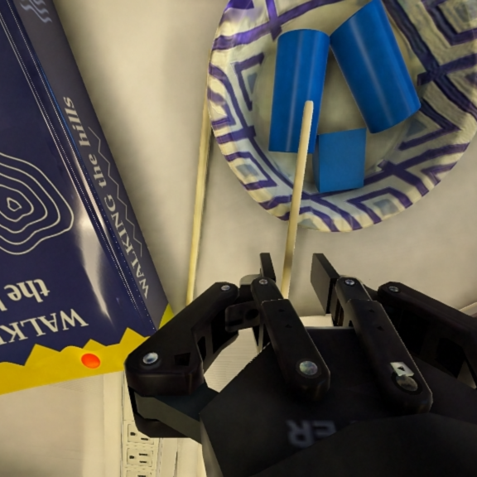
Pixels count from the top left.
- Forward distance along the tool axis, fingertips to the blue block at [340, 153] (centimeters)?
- 1.6cm.
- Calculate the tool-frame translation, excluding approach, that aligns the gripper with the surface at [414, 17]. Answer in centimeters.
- Right by 6.3cm, then up by 14.1cm.
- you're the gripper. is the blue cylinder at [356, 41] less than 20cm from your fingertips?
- Yes.
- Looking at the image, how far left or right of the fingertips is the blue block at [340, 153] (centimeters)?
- Right by 3.1cm.
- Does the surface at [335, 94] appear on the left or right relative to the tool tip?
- Right.
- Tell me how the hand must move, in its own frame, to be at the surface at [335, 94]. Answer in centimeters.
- Right by 2.9cm, then up by 10.6cm, then forward by 3.4cm.
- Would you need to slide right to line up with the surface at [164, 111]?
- No.
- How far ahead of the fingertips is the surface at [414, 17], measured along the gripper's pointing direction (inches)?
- 0.7in.
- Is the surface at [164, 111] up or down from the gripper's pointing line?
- Up.
